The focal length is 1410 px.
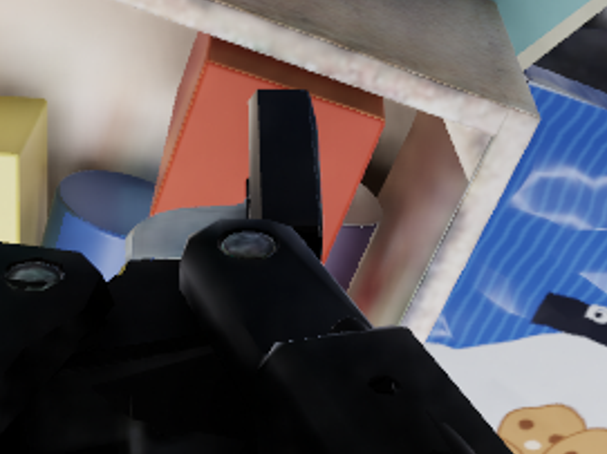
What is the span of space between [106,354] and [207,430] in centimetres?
1.3

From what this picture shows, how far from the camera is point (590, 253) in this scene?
299mm

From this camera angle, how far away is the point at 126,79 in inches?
10.61

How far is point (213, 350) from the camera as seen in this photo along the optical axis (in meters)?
0.117

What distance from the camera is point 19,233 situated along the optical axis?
25.2cm

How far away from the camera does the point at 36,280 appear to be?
0.381 feet

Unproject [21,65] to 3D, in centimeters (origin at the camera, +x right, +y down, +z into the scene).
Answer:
(-5.4, -3.1, 26.8)

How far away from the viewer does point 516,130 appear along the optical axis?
217mm

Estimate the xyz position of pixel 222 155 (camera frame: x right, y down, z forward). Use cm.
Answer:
(-1.2, -1.1, 21.8)

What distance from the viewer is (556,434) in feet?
1.096

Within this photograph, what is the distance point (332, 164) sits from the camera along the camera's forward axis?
0.219 m

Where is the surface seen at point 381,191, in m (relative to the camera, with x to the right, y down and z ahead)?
(0.015, -0.007, 0.279)

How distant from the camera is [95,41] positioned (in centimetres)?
26.6
